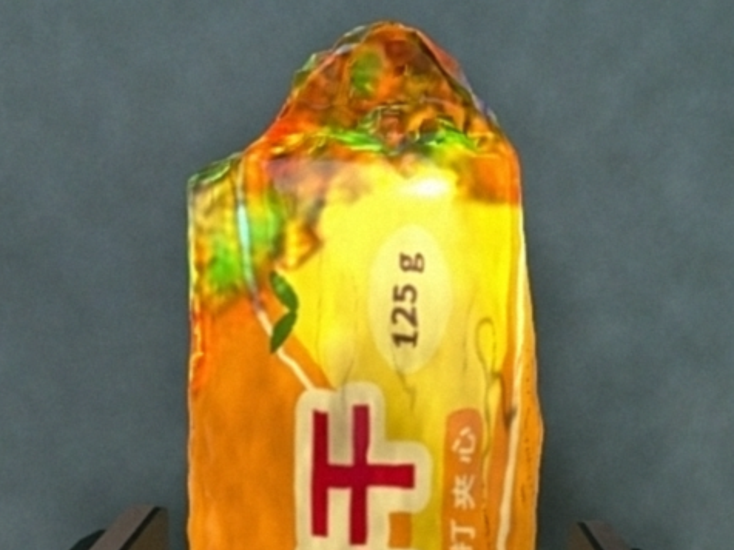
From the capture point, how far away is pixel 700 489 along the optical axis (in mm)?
162

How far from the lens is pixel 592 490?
0.533ft

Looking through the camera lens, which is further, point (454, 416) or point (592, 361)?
point (592, 361)

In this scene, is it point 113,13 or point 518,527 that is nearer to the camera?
point 518,527

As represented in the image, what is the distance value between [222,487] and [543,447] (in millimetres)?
85

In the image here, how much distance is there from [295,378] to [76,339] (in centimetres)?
8.2

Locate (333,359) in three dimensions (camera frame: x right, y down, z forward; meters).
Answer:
(-0.005, 0.013, 0.103)

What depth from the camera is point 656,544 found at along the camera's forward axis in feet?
0.535

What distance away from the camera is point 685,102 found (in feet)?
0.510

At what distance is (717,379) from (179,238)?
0.422 ft

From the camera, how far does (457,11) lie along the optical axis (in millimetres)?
155

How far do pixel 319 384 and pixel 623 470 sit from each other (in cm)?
9.4

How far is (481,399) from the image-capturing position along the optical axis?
10.3cm

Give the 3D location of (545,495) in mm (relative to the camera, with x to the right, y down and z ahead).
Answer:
(42, 52, 163)

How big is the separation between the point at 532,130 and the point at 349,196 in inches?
2.81

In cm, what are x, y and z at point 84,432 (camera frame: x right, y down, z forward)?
(-6.7, 3.7, 16.3)

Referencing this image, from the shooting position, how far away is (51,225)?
0.160 meters

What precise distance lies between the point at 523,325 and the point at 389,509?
3.5 centimetres

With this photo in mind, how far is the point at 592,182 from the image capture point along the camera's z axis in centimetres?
15.7

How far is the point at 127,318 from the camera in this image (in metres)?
0.161

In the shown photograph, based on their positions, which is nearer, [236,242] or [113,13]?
[236,242]
